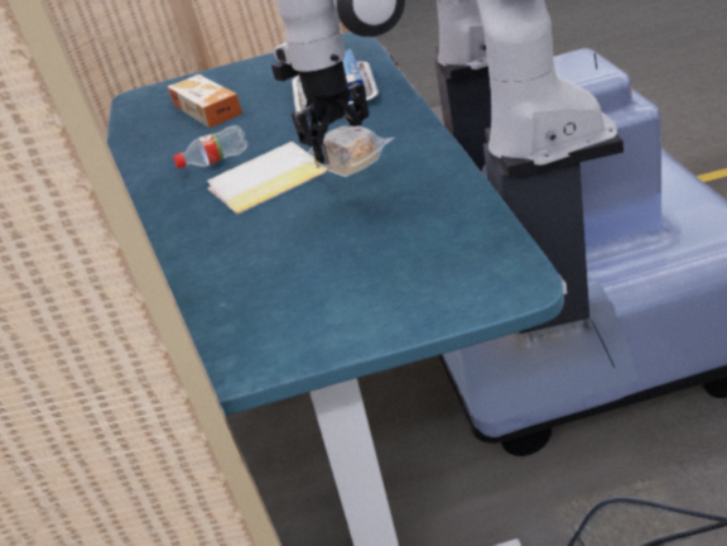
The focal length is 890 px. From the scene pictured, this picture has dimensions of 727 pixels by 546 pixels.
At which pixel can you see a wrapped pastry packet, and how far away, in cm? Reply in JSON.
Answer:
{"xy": [347, 153], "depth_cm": 146.2}

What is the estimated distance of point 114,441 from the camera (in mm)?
1153

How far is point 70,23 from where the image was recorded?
92.65 inches

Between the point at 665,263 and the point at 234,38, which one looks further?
the point at 234,38

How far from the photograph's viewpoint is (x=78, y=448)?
3.774ft

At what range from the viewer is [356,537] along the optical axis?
161.9cm

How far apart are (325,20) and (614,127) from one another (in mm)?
559

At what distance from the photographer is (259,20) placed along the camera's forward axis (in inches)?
101.31

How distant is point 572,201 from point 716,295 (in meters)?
0.428

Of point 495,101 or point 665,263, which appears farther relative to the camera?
point 665,263

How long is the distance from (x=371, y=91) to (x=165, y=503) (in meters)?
1.074

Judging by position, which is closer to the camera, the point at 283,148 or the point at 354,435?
the point at 354,435

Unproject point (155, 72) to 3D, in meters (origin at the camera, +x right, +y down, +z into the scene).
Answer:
(-0.585, -0.564, 2.493)

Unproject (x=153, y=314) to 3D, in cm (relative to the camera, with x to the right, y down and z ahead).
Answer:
(-25.0, 4.9, 105.4)

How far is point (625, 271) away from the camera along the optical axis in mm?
1859

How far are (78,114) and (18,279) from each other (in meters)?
0.221

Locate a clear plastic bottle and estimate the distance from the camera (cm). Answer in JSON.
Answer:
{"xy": [227, 140], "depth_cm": 180.9}

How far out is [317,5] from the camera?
1352 millimetres

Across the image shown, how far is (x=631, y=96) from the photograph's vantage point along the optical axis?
5.834ft
